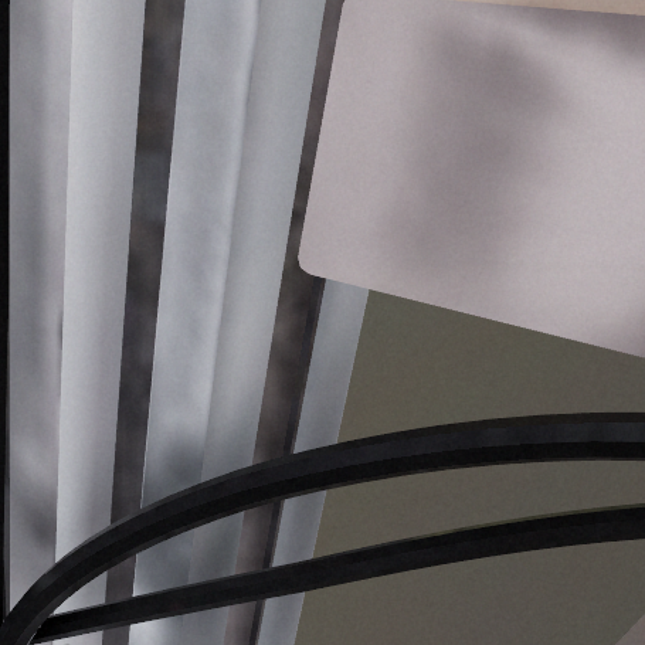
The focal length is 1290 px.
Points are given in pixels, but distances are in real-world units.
Q1. What is the distance between the spot at <245, 566> and the spot at <637, 522>, measured point to point?
A1. 3.2 inches

Q2. How far is the spot at <183, 608> from where the picture was taken?
A2. Roughly 6.3 inches from the viewpoint.

Q3. Tell me the distance between the camera and the spot at <625, 442>.
A3. The camera is 4.8 inches from the spot at <625, 442>.

Q4. Out of the spot at <41, 615> and the spot at <488, 450>, which is closer in?
A4. The spot at <488, 450> is nearer the lens.

Q5. what depth is the spot at <637, 522> at
A5. Roughly 5.1 inches.

Q6. Compare the depth of the spot at <245, 566> and the spot at <638, 445>; which is closer to the camera?
A6. I'd say the spot at <638, 445>.

